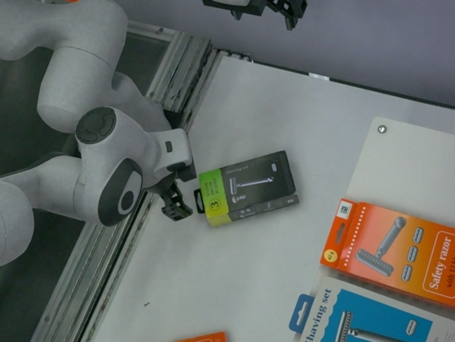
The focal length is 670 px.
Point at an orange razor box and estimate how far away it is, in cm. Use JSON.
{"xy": [398, 247], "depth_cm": 88.3}
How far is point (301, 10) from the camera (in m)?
1.021
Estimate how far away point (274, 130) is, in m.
1.412
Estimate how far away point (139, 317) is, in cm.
133.8
